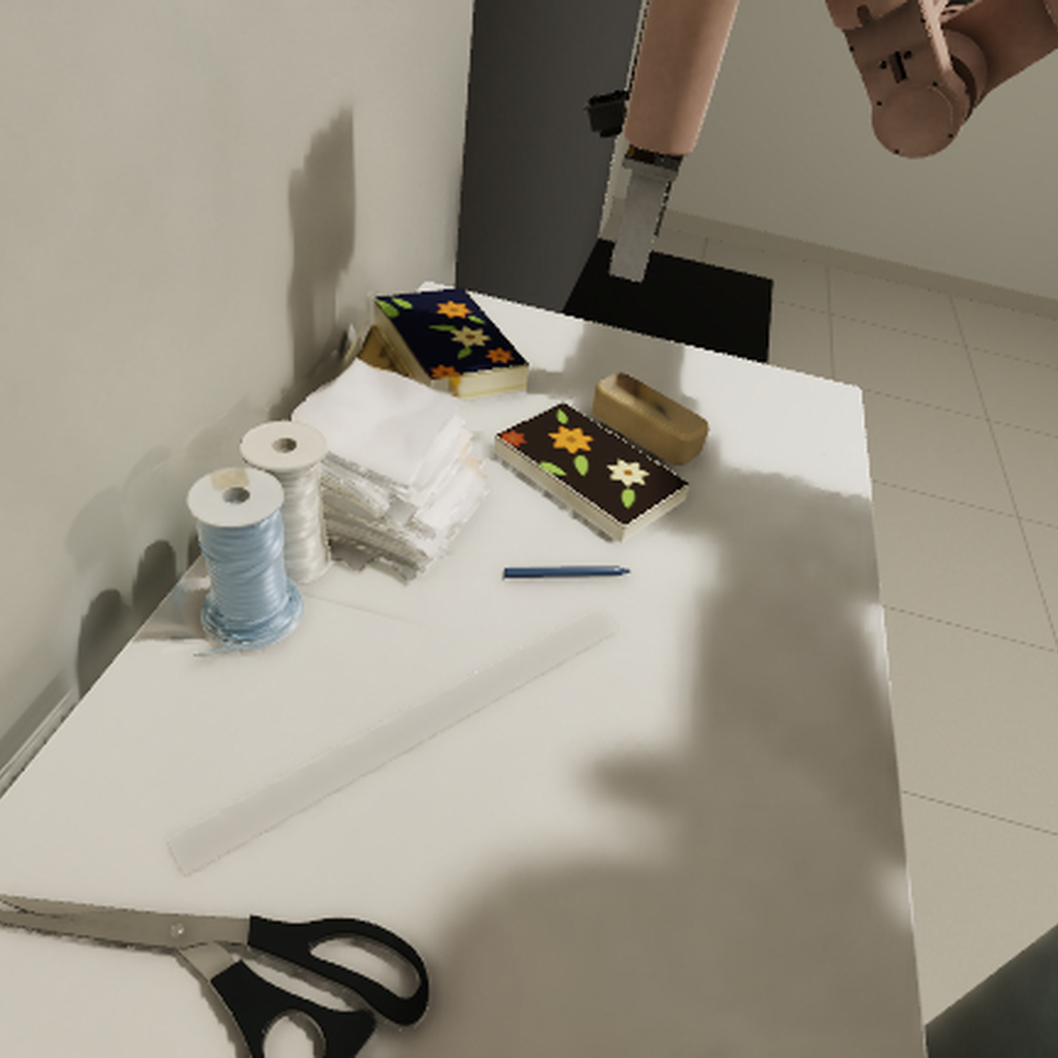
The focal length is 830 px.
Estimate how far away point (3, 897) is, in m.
0.41
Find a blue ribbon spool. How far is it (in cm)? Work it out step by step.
Pixel: (243, 581)
Endpoints: (240, 468), (249, 648)
Apparent span = √((249 - 240)² + (648 - 468)²) = 180 px
True span ≈ 11.9 cm
Depth = focal length · true span / apparent span = 830 · 11.9 / 180 = 54.9 cm
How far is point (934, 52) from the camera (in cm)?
57.6
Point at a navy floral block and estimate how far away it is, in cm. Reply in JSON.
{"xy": [464, 344], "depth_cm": 80.1}
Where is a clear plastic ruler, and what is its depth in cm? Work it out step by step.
Pixel: (302, 784)
Endpoints: (174, 857), (614, 620)
Apparent span = √((614 - 174)² + (857 - 620)²) = 500 px
True span ≈ 30.9 cm
Depth = focal length · true span / apparent span = 830 · 30.9 / 500 = 51.3 cm
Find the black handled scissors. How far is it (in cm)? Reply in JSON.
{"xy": [297, 944], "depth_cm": 40.6}
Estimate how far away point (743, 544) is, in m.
0.69
